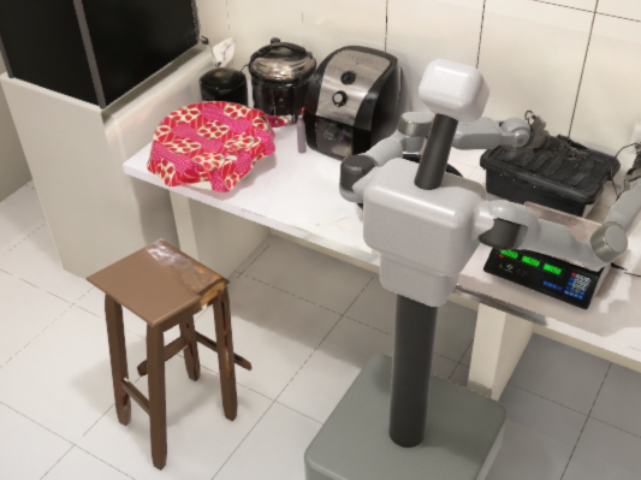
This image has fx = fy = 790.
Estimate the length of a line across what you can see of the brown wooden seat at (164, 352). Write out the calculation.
Physical span ≈ 48.3 cm
Endpoints: (110, 367), (231, 335)
Span in the image = √((231 - 110)² + (367 - 335)²) = 125 px
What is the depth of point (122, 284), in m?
2.733
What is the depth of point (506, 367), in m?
3.164
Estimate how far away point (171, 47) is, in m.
3.212
